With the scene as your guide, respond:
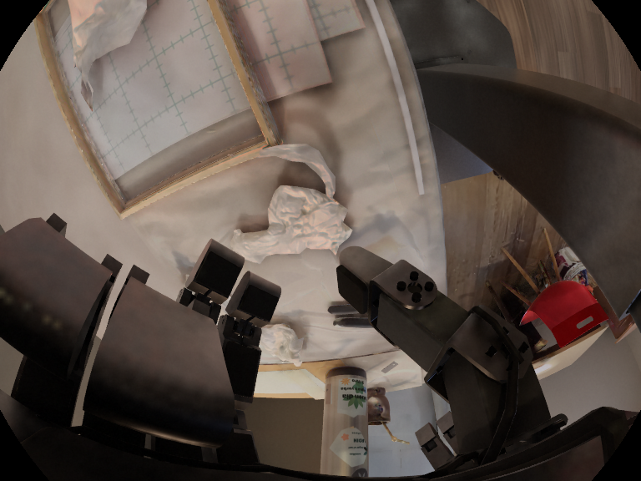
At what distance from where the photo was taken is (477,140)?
31.2cm

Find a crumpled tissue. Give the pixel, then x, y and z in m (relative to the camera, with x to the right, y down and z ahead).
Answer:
(290,225), at (-0.028, -0.014, 0.230)

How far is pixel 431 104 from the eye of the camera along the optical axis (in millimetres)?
457

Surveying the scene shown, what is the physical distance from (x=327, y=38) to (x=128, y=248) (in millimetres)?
346

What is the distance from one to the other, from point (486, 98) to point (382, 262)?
0.294m

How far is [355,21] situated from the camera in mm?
126

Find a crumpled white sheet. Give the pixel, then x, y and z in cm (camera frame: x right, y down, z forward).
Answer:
(86,88), at (-22.0, -14.2, 12.8)

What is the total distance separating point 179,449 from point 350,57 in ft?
0.806

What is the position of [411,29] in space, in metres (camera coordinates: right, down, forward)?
(0.222, -0.517, 0.430)

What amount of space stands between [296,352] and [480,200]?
129.8cm

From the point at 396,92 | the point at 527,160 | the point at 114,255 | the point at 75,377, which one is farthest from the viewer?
the point at 114,255

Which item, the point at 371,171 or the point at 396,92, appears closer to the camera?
the point at 396,92

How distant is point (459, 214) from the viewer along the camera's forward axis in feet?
4.057

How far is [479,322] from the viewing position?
0.074 metres

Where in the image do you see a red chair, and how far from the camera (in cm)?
(562, 300), 86.2 cm

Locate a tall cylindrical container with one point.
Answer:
(339,435)

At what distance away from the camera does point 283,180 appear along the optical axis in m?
0.214

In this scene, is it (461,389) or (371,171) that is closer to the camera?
(461,389)

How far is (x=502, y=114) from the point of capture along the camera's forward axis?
0.714ft

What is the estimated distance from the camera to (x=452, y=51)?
44.7 centimetres

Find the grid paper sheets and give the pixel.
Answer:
[301,57]

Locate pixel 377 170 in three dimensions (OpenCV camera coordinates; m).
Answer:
(0.049, -0.059, 0.203)
